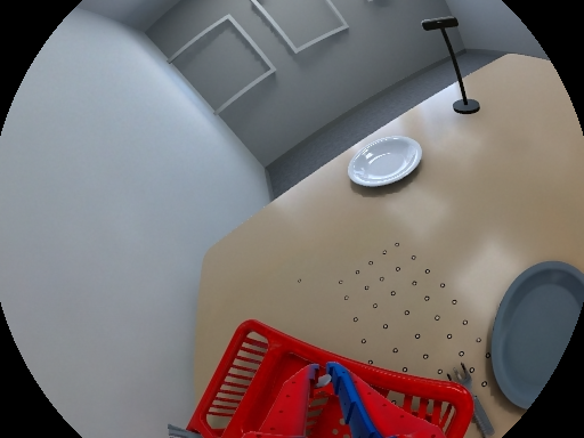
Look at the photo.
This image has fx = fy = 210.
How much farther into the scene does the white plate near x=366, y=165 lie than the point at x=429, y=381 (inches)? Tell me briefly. by 13.3 inches
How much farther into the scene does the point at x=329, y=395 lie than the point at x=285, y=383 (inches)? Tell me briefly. by 4.3 inches
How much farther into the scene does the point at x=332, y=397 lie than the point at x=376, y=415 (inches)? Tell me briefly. by 5.5 inches
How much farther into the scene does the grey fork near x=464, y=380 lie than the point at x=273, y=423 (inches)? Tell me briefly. by 2.7 inches
